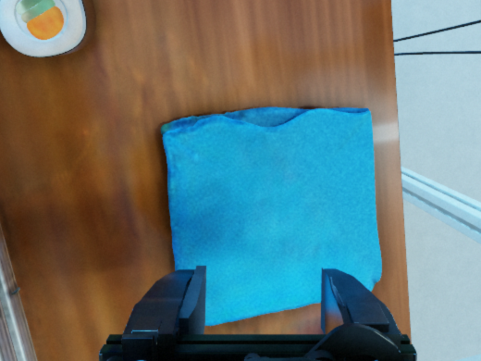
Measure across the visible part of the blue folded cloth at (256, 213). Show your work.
Physical size ≈ 10.6 cm
Edges: (171, 222), (375, 202)
Apparent size = sqrt((375 - 171)^2 + (222 - 202)^2) = 205 px
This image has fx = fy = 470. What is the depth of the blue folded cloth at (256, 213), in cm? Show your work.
Depth = focal length * physical size / apparent size = 470 * 10.6 / 205 = 24.3 cm
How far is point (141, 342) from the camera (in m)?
0.14
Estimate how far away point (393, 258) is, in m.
0.27
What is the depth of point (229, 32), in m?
0.22
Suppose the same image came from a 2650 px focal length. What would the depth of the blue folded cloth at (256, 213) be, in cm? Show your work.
Depth = focal length * physical size / apparent size = 2650 * 10.6 / 205 = 137.0 cm
